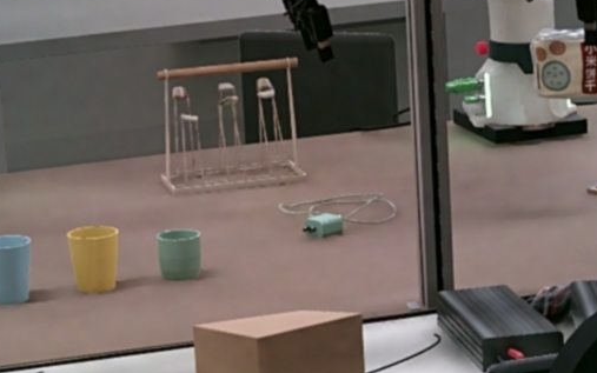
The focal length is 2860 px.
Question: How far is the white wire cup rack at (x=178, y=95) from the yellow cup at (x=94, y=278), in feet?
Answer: Roughly 2.4 feet in a straight line.

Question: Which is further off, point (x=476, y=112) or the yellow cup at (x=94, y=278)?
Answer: Point (x=476, y=112) is further away.

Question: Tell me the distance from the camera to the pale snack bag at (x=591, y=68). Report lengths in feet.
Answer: 14.3 feet, roughly.

